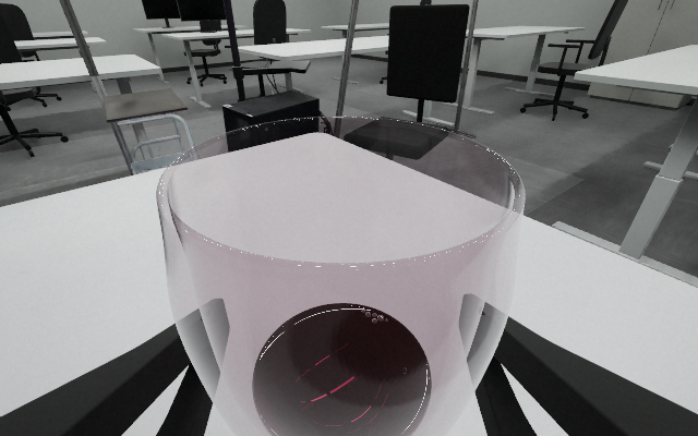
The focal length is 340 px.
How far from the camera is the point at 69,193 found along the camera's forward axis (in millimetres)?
523

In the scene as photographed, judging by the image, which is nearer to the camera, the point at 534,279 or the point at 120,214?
the point at 534,279

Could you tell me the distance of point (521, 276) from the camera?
348 millimetres

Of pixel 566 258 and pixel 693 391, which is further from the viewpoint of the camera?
pixel 566 258

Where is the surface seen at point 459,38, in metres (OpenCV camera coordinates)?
(0.572, -0.928, 1.770)

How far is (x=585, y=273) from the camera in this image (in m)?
0.351

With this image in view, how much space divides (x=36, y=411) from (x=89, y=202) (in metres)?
0.551

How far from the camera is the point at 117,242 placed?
1.345ft

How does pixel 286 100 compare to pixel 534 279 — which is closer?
pixel 534 279

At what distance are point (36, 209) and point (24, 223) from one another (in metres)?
0.040

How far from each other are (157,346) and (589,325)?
33.6cm

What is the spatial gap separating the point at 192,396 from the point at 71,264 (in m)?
0.384

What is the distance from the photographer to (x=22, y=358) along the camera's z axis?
27.4cm

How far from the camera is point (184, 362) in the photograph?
8.6 cm

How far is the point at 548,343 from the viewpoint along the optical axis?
76mm

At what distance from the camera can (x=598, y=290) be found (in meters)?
0.329

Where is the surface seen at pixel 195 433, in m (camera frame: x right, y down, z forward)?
(-0.041, 0.058, 0.092)
